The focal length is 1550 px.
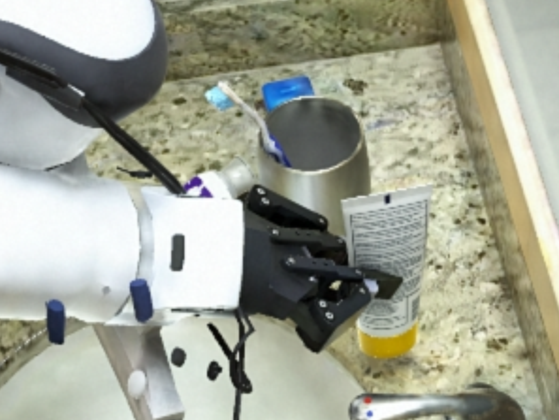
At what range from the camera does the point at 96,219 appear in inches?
34.94

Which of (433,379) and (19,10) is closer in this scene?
(19,10)

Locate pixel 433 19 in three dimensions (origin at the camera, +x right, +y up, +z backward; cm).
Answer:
(13.3, 16.3, -133.7)

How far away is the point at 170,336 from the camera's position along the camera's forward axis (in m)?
1.252

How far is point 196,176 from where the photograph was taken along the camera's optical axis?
4.042ft

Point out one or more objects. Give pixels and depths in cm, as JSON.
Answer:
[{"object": "white tube", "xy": [384, 236], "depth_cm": 102.5}, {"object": "toothbrush", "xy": [223, 96], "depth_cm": 109.4}, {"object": "chrome faucet", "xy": [501, 419], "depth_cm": 99.7}]

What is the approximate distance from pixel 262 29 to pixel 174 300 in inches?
18.68

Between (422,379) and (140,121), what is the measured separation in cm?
35.4

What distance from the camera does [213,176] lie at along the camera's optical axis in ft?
4.050

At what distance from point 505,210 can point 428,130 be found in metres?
0.163

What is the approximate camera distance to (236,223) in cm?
88.5

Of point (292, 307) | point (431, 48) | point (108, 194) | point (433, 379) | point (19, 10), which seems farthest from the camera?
point (431, 48)

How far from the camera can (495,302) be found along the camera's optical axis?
1178 mm

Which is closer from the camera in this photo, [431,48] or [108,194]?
[108,194]

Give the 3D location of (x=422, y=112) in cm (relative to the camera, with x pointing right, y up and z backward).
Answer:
(12.1, 8.3, -131.0)

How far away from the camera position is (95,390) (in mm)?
1246

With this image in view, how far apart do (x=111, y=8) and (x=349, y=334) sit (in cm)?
41.4

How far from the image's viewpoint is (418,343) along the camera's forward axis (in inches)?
45.61
